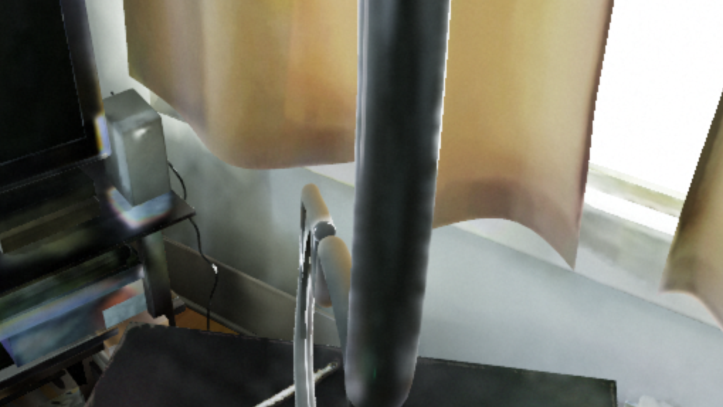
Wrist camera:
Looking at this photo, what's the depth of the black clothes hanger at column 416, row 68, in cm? approx. 6.4 centimeters
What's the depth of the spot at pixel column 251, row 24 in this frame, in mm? approx. 1576 millimeters
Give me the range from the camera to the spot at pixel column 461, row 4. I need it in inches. approx. 54.3 inches
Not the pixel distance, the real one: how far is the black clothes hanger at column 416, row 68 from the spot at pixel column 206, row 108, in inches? approx. 68.5 inches
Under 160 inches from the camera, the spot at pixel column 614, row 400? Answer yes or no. yes
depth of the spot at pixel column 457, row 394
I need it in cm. approx. 166.8 centimeters
